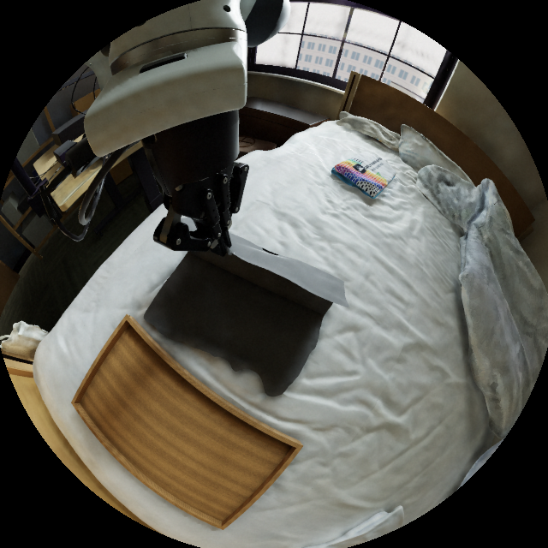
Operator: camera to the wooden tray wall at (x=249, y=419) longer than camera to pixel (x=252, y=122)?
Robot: No.
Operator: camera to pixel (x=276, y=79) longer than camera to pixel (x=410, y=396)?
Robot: Yes.
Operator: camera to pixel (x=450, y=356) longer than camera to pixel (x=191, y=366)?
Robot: Yes.
